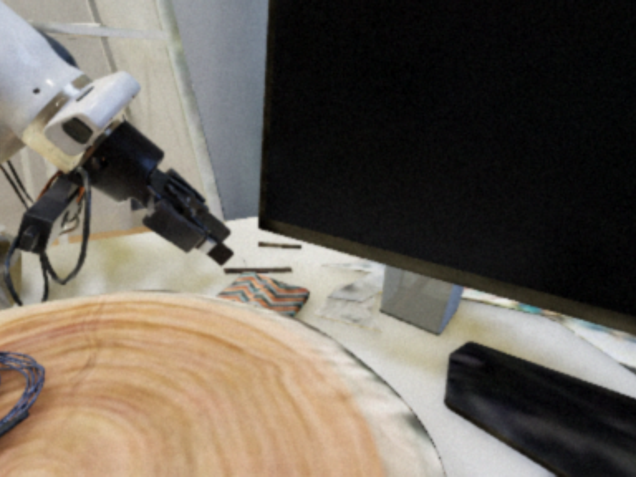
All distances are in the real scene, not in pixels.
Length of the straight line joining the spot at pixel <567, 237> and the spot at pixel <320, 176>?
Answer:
Approximately 6.8 inches
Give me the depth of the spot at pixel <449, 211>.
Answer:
Approximately 11.8 inches
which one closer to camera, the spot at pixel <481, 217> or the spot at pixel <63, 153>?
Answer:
The spot at pixel <481, 217>
